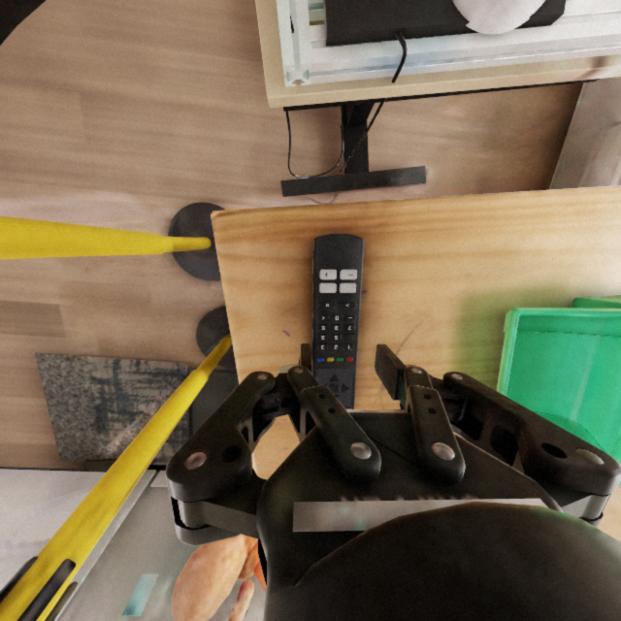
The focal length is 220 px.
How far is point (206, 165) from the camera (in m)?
0.995
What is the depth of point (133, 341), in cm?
118.7
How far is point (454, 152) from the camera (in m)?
1.019
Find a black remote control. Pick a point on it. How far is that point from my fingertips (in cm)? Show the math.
Where the fingertips would meet: pixel (342, 354), depth: about 16.8 cm
Black remote control: pixel (335, 279), depth: about 16.6 cm
Ahead = object depth - fingertip depth = 16.6 - 16.8 = -0.2 cm
Right of the fingertips: about -0.5 cm
Down from the fingertips: about -5.5 cm
Distance = sqrt(ahead^2 + right^2 + down^2) = sqrt((-0.2)^2 + (-0.5)^2 + (-5.5)^2) = 5.5 cm
